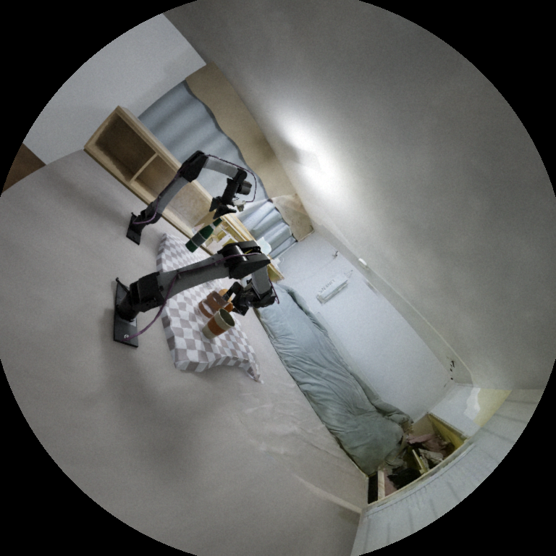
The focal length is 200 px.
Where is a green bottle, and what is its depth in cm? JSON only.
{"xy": [201, 235], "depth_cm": 106.2}
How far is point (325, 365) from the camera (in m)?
1.386
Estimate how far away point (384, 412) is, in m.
1.164
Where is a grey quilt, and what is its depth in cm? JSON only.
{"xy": [355, 424], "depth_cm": 101.8}
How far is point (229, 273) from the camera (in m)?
0.546
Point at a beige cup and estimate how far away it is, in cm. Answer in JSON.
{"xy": [224, 322], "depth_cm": 64.5}
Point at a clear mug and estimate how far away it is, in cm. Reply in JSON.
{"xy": [201, 310], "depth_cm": 70.1}
